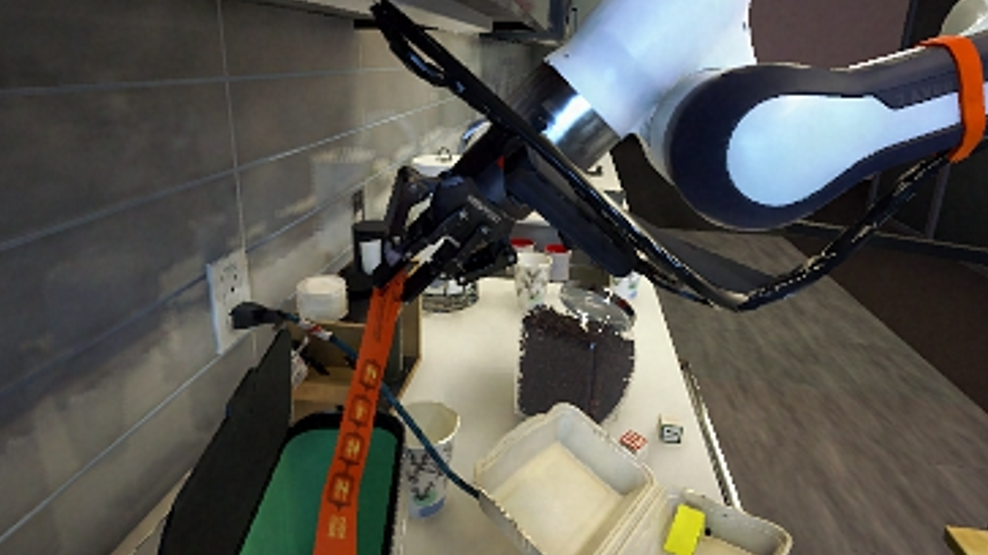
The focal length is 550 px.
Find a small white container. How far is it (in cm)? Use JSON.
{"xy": [317, 295], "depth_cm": 72.6}
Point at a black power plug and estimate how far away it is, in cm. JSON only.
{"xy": [257, 316], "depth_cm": 64.1}
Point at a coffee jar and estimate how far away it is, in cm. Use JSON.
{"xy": [564, 363], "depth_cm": 78.0}
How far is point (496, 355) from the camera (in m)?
1.040
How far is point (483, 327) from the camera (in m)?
1.143
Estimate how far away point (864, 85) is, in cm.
30.4
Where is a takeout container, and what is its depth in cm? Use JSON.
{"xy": [621, 529], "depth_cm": 60.1}
